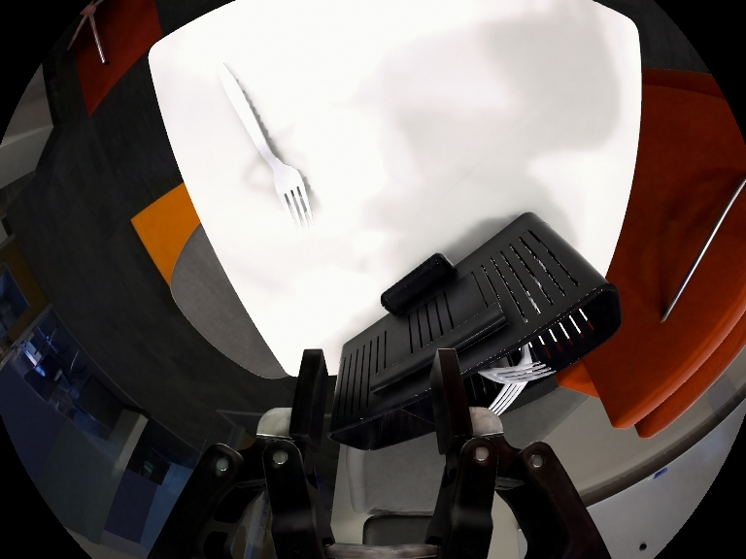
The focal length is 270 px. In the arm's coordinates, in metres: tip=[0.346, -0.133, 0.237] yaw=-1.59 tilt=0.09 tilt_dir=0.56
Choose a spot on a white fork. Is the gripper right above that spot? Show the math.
White fork: pixel (488, 373)
Where the gripper would land: (384, 223)
Gap right in the image ≈ 0.068 m
Gap up in the image ≈ -0.046 m
Image right, in the arm's axes = (cos(yaw), sin(yaw)) = (cos(-1.59), sin(-1.59)) = (-0.019, -1.000)
Image up, in the arm's axes = (-sin(yaw), cos(yaw)) = (1.000, -0.019)
Move = gap right · image right + gap up · image up = 0.068 · (-0.019, -1.000) + (-0.046) · (1.000, -0.019) = (-0.047, -0.067) m
New position = tip + move = (0.346, -0.133) + (-0.047, -0.067) = (0.299, -0.200) m
Length of the move = √((-0.047)² + (-0.067)²) = 0.082 m
Lined up (within 0.02 m)? 0.082 ≥ 0.02, so no
